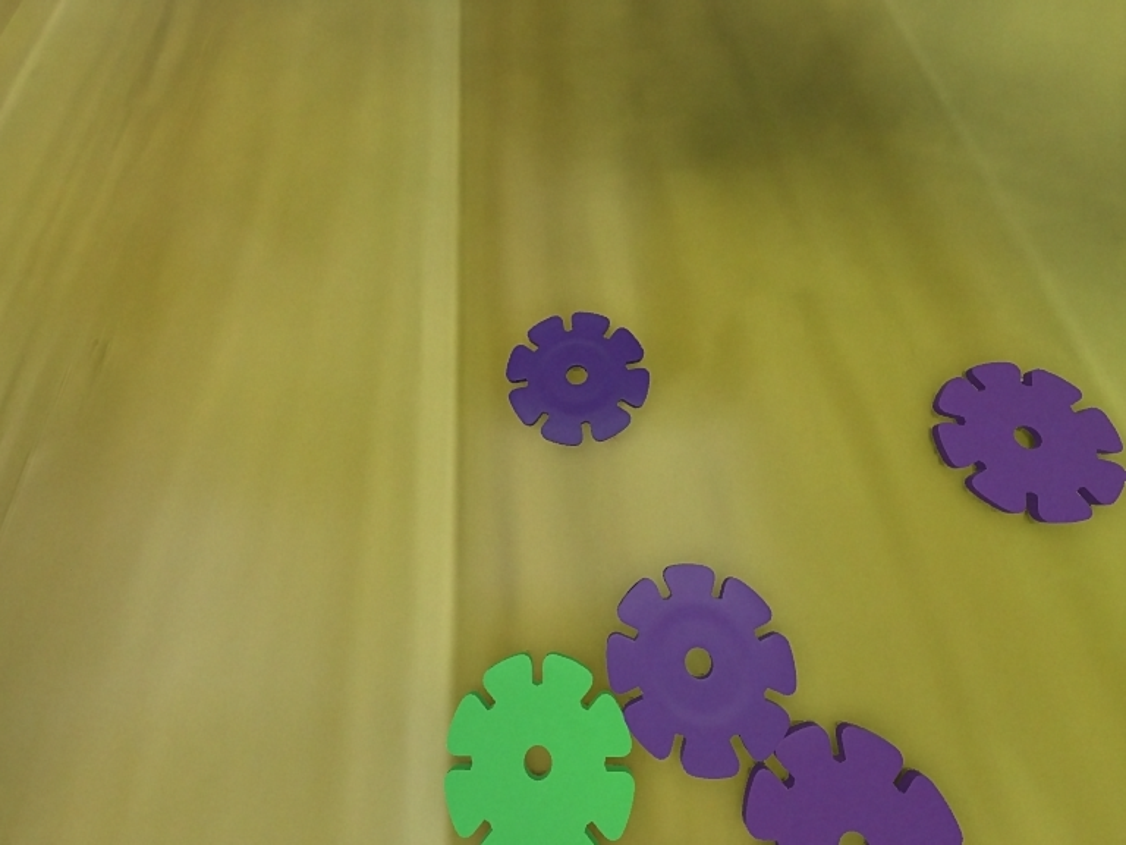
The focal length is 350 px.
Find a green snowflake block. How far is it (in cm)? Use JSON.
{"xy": [486, 784], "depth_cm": 5.8}
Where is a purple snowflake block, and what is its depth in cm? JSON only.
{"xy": [1053, 464], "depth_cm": 6.7}
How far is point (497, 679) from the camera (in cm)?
6.2
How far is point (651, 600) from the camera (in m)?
0.06
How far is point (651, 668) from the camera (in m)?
0.06
